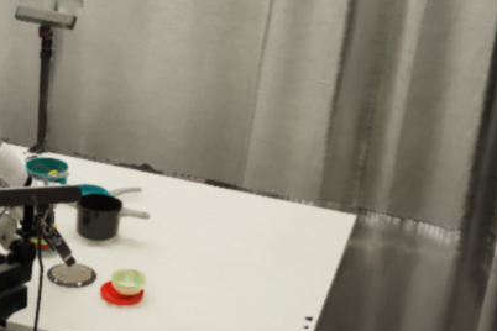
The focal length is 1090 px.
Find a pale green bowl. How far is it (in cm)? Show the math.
Location: (125, 277)
Endpoints: (112, 282), (145, 282)
Span in pixels = 145 - 112 = 33 px
True span ≈ 7.5 cm
Depth = focal length * true span / span in pixels = 1090 * 7.5 / 33 = 247.7 cm
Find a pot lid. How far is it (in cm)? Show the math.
Location: (63, 276)
Endpoints: (47, 275), (96, 275)
Span in pixels = 96 - 47 = 49 px
True span ≈ 11.2 cm
Depth = focal length * true span / span in pixels = 1090 * 11.2 / 49 = 249.1 cm
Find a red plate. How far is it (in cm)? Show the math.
Location: (108, 288)
Endpoints: (100, 289), (140, 300)
Span in pixels = sqrt((140 - 100)^2 + (300 - 289)^2) = 41 px
True span ≈ 9.7 cm
Depth = focal length * true span / span in pixels = 1090 * 9.7 / 41 = 257.9 cm
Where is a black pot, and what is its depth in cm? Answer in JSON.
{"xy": [101, 216], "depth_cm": 263.1}
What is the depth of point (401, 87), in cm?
309.5
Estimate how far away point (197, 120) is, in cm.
322.5
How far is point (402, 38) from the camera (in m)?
3.064
